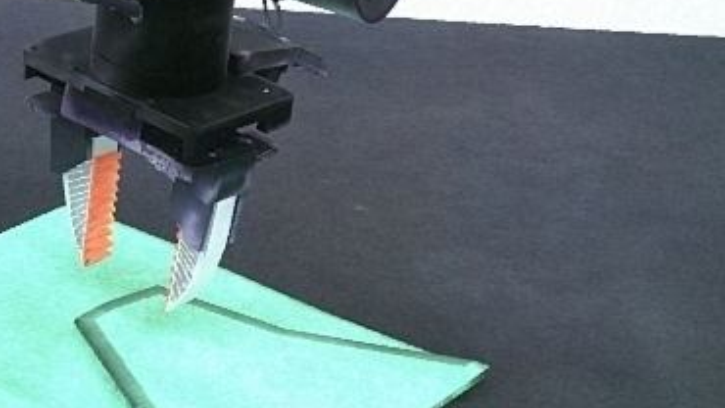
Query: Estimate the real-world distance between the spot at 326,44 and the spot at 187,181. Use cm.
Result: Around 42.0 centimeters.
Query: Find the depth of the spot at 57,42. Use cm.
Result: The camera is 106.6 centimeters from the spot at 57,42.
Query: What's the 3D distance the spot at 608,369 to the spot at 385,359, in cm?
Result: I'd say 10.3 centimeters.
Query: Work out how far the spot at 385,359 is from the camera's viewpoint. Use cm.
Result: 107.1 centimeters from the camera.
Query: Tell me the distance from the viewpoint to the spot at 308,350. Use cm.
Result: The spot at 308,350 sits about 107.3 centimeters away.
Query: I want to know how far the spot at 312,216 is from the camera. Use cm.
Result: 122.3 centimeters.
